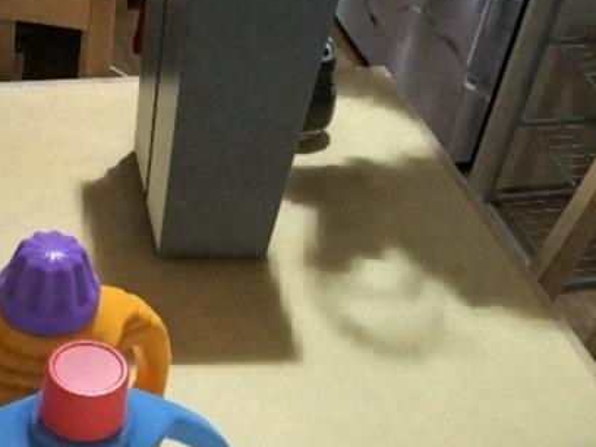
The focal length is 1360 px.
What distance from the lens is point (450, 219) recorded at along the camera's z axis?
154.4cm

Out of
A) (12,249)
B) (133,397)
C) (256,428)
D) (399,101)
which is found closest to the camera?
(133,397)

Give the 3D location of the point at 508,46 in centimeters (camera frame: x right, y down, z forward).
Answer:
(43.5, -36.5, 281.5)

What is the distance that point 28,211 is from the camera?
1412mm

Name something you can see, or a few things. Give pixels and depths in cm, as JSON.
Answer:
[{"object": "gray bin", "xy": [205, 84], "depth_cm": 126.2}]

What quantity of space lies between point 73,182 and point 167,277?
170 millimetres

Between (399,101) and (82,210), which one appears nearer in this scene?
(82,210)

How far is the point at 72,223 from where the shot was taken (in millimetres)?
1411

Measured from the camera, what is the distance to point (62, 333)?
0.94 meters

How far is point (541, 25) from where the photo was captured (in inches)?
107.13

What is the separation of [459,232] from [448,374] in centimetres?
23.5

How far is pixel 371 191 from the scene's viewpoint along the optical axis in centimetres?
155.6

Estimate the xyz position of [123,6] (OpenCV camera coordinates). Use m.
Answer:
(-0.408, -0.507, 3.270)

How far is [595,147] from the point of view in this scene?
3024 millimetres

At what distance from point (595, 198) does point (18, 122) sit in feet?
2.14

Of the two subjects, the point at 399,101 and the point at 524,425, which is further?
the point at 399,101

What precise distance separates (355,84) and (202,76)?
49.8cm

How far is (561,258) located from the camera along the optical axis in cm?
160.1
